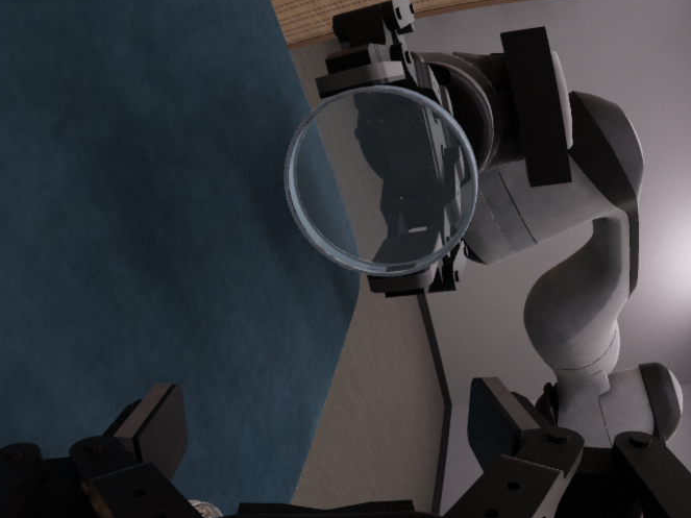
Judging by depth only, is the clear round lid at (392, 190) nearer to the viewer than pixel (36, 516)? no
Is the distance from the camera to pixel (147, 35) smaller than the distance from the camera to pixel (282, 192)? yes
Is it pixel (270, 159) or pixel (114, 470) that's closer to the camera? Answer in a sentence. That would be pixel (114, 470).
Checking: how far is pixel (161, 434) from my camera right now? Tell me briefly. Close to 11.7 cm.
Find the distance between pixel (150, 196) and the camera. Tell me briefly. Estimated at 30.7 cm.
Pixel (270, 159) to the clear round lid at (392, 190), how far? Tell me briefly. Straight line: 34.4 cm.
